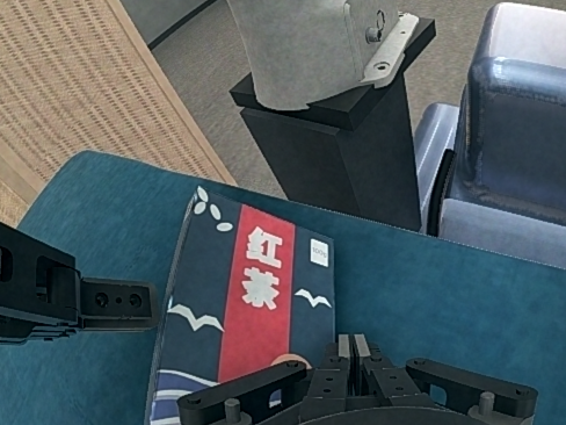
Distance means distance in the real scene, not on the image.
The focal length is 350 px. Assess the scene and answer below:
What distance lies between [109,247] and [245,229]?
8.70 inches

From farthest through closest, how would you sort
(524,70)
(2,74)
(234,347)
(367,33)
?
(2,74) > (367,33) > (524,70) > (234,347)

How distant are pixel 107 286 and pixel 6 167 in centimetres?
81.6

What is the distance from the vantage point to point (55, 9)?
2.075 feet

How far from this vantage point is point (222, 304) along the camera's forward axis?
6.51 inches

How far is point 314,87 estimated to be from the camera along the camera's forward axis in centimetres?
30.9

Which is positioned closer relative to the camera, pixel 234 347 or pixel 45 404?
pixel 234 347

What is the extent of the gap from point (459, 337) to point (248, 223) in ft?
0.453

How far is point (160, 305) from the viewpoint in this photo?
26.8 centimetres

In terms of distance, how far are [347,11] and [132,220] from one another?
292 mm

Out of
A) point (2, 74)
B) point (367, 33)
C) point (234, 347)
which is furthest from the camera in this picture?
point (2, 74)

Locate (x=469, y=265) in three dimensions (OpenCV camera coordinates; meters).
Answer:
(0.115, 0.033, 0.193)

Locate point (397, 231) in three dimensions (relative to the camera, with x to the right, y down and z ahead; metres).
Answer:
(0.078, 0.013, 0.228)

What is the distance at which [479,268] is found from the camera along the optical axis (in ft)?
0.621

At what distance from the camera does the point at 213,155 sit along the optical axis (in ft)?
3.906

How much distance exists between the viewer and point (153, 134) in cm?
98.5

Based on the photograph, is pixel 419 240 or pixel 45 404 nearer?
pixel 419 240

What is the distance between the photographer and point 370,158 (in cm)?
37.7

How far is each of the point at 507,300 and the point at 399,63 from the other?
25.3 cm

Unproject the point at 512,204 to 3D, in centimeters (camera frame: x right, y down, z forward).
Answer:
(27.2, -1.0, 35.3)

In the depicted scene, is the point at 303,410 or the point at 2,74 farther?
the point at 2,74

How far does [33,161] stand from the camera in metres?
0.720

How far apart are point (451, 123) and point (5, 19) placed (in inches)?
43.15
